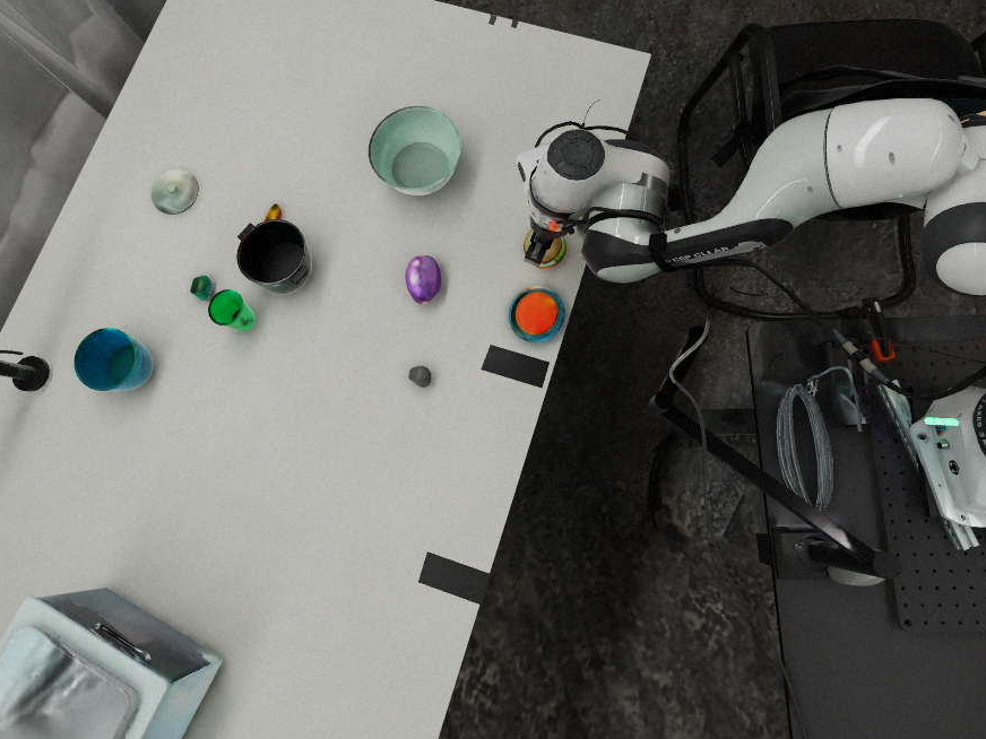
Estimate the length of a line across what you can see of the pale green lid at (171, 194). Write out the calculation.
Actual size ≈ 9.1 cm
Edges: (157, 208), (192, 174)
Apparent size = √((192 − 157)² + (208 − 174)²) = 49 px
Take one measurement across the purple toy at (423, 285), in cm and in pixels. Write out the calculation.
Actual size ≈ 8.2 cm
Edges: (423, 255), (423, 303)
Apparent size = 303 − 255 = 48 px
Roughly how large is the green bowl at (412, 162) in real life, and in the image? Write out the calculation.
Actual size ≈ 16.1 cm
Edges: (375, 129), (454, 168)
Apparent size = √((454 − 375)² + (168 − 129)²) = 88 px
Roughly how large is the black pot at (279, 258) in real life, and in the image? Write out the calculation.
Actual size ≈ 12.5 cm
Edges: (236, 257), (311, 257)
Apparent size = 311 − 236 = 75 px
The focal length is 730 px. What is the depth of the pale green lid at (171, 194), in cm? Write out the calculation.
Distance = focal length × actual size / apparent size = 730 × 9.1 / 49 = 135.6 cm
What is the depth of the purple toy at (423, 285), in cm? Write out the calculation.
Distance = focal length × actual size / apparent size = 730 × 8.2 / 48 = 124.7 cm
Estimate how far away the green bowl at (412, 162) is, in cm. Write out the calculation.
Distance = focal length × actual size / apparent size = 730 × 16.1 / 88 = 133.6 cm
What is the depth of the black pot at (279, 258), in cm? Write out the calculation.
Distance = focal length × actual size / apparent size = 730 × 12.5 / 75 = 121.7 cm
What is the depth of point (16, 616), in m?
1.02
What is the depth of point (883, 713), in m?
1.12
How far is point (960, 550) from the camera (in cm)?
115.0
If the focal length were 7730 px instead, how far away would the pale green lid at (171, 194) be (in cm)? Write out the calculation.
Distance = focal length × actual size / apparent size = 7730 × 9.1 / 49 = 1435.6 cm
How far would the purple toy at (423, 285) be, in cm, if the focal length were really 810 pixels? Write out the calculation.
Distance = focal length × actual size / apparent size = 810 × 8.2 / 48 = 138.4 cm
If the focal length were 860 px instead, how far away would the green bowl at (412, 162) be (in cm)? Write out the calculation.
Distance = focal length × actual size / apparent size = 860 × 16.1 / 88 = 157.3 cm
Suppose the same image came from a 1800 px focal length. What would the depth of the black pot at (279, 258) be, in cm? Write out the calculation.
Distance = focal length × actual size / apparent size = 1800 × 12.5 / 75 = 300.0 cm
